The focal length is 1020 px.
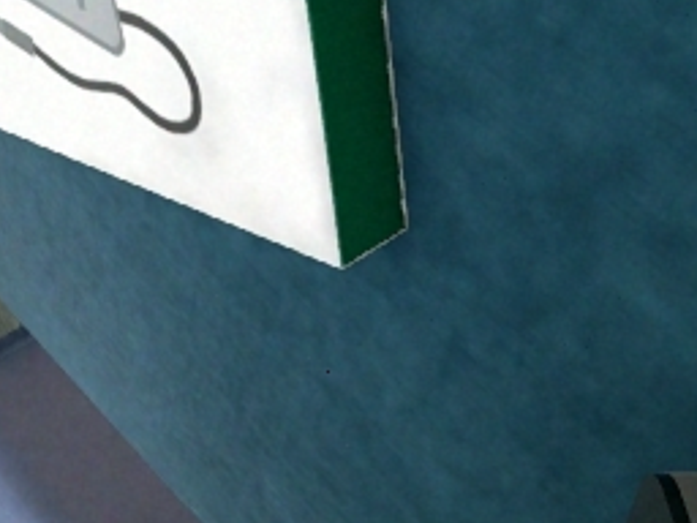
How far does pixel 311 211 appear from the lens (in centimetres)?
22.3

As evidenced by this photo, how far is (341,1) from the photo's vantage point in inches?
7.92

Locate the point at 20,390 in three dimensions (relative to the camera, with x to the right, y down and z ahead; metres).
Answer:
(-0.201, 0.079, 0.613)

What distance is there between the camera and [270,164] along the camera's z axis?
226 mm

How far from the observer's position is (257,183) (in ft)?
0.764

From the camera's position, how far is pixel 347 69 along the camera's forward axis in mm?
208

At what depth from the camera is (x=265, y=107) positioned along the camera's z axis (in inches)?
8.57

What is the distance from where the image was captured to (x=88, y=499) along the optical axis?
0.580 meters

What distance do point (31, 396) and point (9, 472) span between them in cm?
5.2

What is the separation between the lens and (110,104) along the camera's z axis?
0.860 ft

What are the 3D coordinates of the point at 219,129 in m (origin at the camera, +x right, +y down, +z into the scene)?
(-0.030, -0.030, 0.233)

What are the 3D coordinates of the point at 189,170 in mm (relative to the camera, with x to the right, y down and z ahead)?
(-39, -22, 250)

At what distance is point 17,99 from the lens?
29.8 cm

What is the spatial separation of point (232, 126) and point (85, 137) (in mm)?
69

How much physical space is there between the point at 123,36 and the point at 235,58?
0.133 ft
